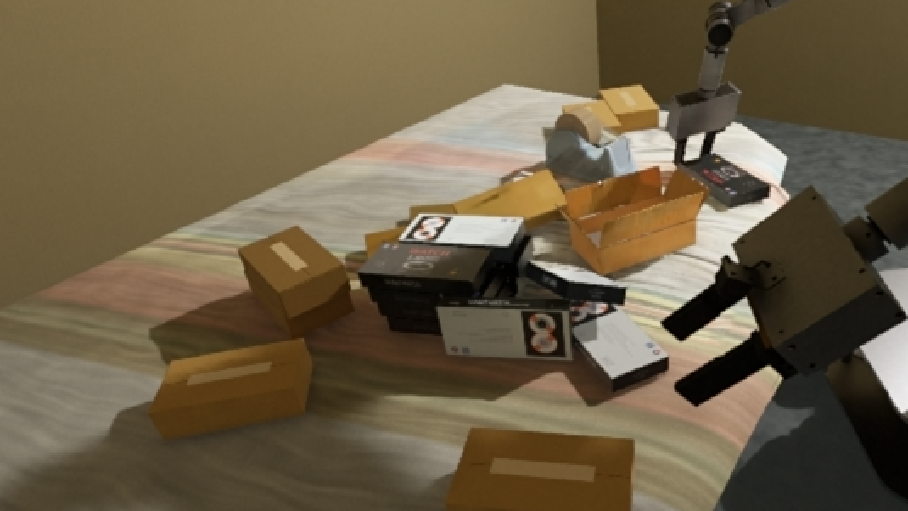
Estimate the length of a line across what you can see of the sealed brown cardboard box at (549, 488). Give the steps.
True size ~ 20.5 cm
Opposite edges: (451, 481), (632, 495)
Size in the image = sqrt((632 - 451)**2 + (495 - 481)**2) = 182 px
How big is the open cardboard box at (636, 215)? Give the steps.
True size ~ 26.0 cm
Opposite edges: (572, 237), (709, 192)
Size in the image = sqrt((709 - 572)**2 + (237 - 192)**2) = 144 px
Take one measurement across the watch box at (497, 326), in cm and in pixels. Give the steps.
True size ~ 20.2 cm
Opposite edges: (441, 324), (573, 330)
Size in the image = sqrt((573 - 441)**2 + (330 - 324)**2) = 132 px
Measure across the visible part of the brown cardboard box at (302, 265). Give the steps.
True size ~ 14.2 cm
Opposite edges: (258, 286), (331, 252)
Size in the image = sqrt((331 - 258)**2 + (286 - 252)**2) = 81 px
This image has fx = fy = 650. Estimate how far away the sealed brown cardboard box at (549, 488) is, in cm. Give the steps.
Distance = focal length * true size / size in the image = 650 * 20.5 / 182 = 73.2 cm
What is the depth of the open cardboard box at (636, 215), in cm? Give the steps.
Distance = focal length * true size / size in the image = 650 * 26.0 / 144 = 117.4 cm
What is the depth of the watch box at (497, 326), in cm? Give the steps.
Distance = focal length * true size / size in the image = 650 * 20.2 / 132 = 99.5 cm
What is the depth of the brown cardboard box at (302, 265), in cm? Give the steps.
Distance = focal length * true size / size in the image = 650 * 14.2 / 81 = 114.0 cm
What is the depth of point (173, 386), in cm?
95.4
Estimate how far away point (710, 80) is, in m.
1.315
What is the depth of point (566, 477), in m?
0.739
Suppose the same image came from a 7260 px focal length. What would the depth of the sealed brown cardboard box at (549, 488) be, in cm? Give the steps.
Distance = focal length * true size / size in the image = 7260 * 20.5 / 182 = 817.7 cm
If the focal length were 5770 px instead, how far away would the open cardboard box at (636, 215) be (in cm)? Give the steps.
Distance = focal length * true size / size in the image = 5770 * 26.0 / 144 = 1041.8 cm
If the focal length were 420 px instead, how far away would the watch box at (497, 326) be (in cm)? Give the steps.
Distance = focal length * true size / size in the image = 420 * 20.2 / 132 = 64.3 cm
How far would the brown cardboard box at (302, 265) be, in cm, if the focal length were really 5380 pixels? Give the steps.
Distance = focal length * true size / size in the image = 5380 * 14.2 / 81 = 943.2 cm
